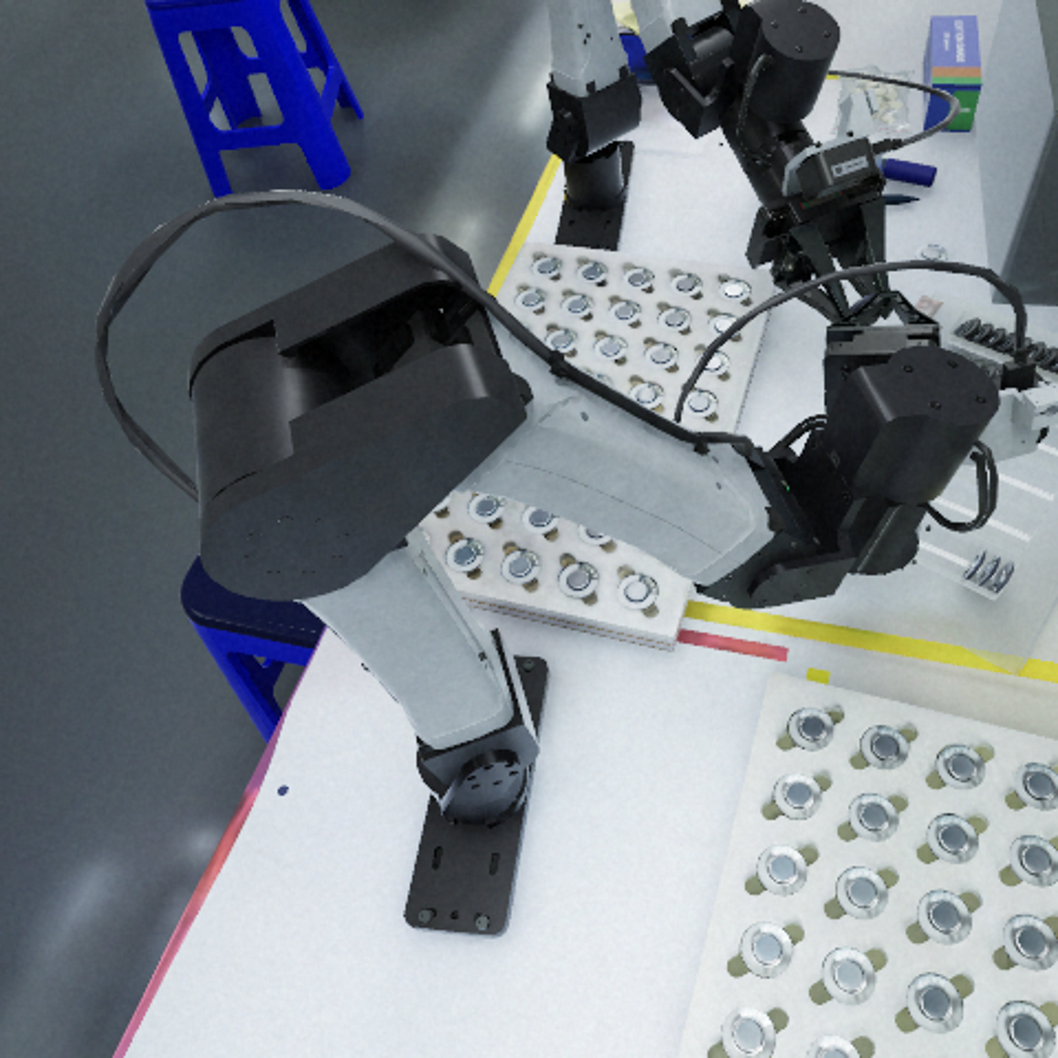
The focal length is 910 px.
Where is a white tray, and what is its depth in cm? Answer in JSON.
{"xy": [909, 787], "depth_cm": 59.9}
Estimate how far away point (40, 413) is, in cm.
199.4
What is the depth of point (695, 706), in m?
0.68
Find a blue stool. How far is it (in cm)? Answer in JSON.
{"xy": [300, 109], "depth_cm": 221.2}
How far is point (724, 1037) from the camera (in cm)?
53.0
